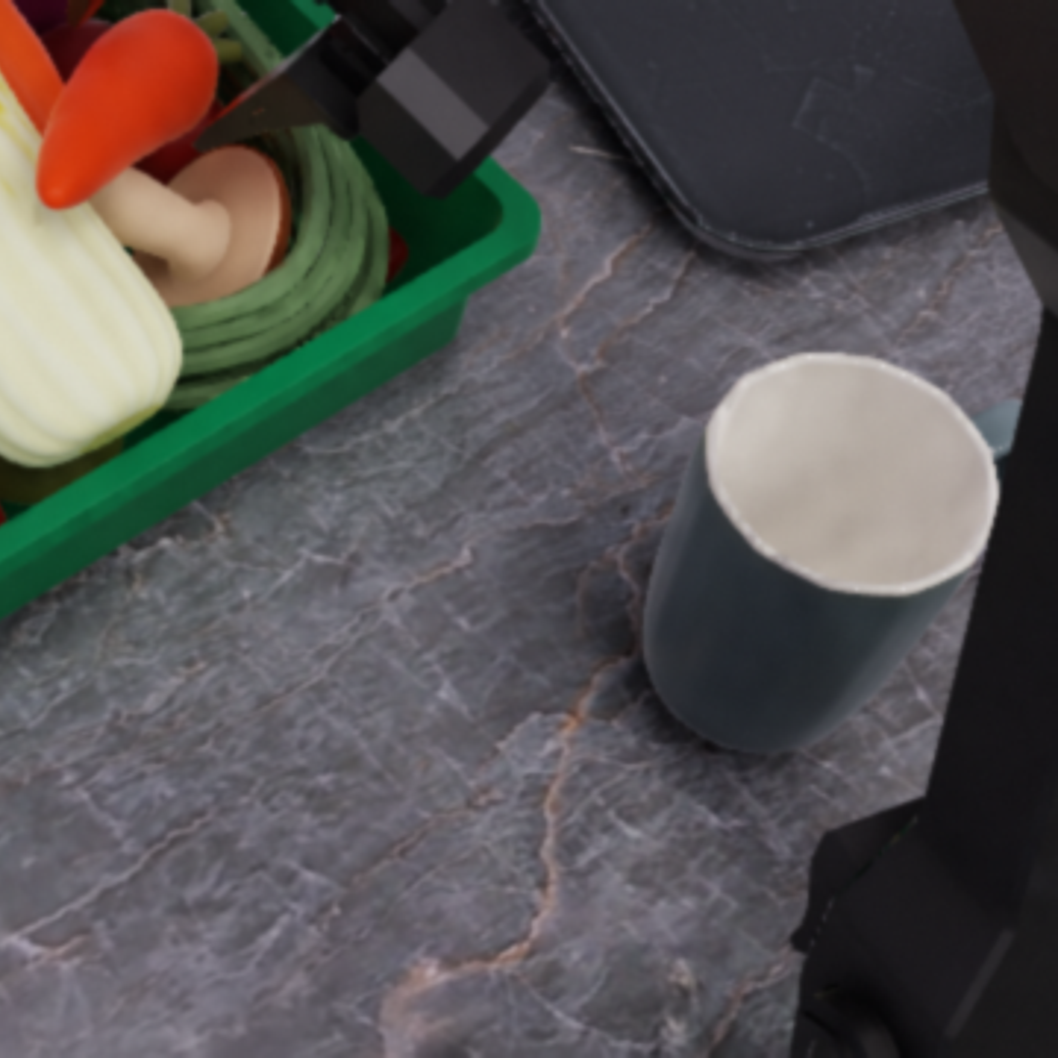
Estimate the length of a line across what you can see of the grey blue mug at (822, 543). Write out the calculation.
Actual size ≈ 12.4 cm
Endpoints: (753, 751), (884, 361)
Apparent size = √((884 − 753)² + (751 − 361)²) = 411 px
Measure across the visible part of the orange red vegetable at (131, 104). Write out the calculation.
Actual size ≈ 4.0 cm
Endpoints: (91, 45), (160, 146)
Apparent size = √((160 − 91)² + (146 − 45)²) = 122 px
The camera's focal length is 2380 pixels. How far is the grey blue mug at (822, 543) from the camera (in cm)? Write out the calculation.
Distance = focal length × actual size / apparent size = 2380 × 12.4 / 411 = 71.8 cm
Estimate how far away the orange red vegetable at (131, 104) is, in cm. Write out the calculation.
Distance = focal length × actual size / apparent size = 2380 × 4.0 / 122 = 78.0 cm
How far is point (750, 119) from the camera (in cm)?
88.7
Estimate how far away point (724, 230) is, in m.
0.83
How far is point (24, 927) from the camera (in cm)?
69.1
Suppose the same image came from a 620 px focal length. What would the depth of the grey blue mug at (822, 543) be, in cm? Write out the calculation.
Distance = focal length × actual size / apparent size = 620 × 12.4 / 411 = 18.7 cm
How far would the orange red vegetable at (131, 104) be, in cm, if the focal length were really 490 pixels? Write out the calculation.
Distance = focal length × actual size / apparent size = 490 × 4.0 / 122 = 16.1 cm
